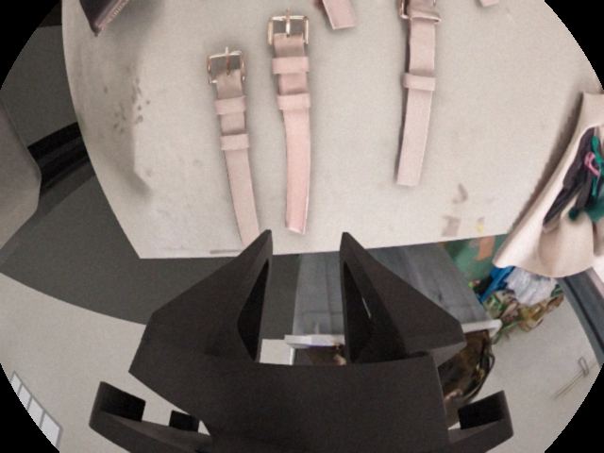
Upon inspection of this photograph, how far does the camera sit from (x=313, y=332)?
0.676m

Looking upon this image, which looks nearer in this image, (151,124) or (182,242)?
(151,124)

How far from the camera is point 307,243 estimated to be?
0.221 meters

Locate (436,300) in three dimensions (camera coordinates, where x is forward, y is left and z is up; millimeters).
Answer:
(785, -547, -301)

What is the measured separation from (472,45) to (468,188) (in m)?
0.131

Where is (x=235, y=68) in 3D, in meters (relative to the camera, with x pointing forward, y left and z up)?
(0.128, 0.046, 0.110)

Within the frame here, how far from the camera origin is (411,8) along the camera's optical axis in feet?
0.282

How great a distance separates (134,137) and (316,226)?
189 mm

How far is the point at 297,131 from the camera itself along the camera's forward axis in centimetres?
15.2

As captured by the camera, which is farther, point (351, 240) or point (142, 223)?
point (142, 223)

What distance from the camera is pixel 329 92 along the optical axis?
0.139 meters

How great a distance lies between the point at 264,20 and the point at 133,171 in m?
0.175

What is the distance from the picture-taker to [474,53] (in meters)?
0.105

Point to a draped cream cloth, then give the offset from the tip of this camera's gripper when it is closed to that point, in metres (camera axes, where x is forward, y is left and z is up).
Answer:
(554, 251), offset (0.051, -0.337, -0.027)

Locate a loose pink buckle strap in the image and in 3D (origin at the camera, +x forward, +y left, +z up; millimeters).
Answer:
(295, 135), at (155, 4, 65)

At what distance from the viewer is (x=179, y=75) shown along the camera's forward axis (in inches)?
5.02

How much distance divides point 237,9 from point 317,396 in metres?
0.197

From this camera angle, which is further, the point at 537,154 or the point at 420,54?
the point at 537,154

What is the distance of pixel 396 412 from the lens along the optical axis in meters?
0.031
